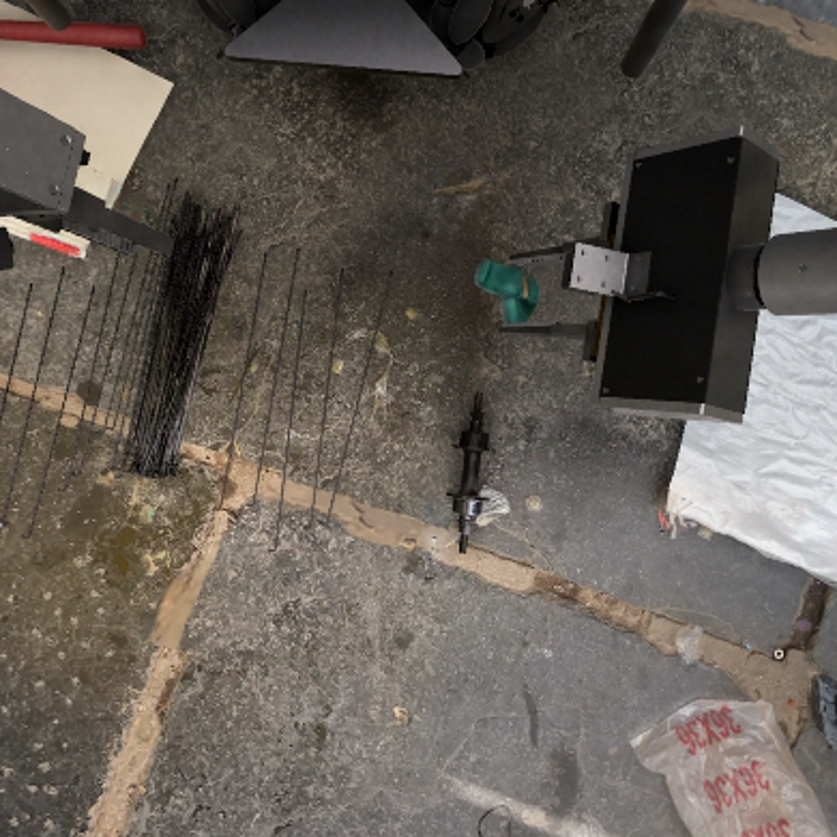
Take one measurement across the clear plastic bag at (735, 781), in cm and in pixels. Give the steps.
Physical size ~ 12.1 cm
Endpoints: (676, 810), (791, 754)
Size in pixels = sqrt((791 - 676)**2 + (810 - 754)**2) = 128 px
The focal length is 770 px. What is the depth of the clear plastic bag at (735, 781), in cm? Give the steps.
Depth = focal length * physical size / size in pixels = 770 * 12.1 / 128 = 72.8 cm
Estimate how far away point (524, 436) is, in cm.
75.5
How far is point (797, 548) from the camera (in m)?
0.733
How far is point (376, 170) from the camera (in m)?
0.766
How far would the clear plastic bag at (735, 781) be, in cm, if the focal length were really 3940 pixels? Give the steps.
Depth = focal length * physical size / size in pixels = 3940 * 12.1 / 128 = 372.5 cm
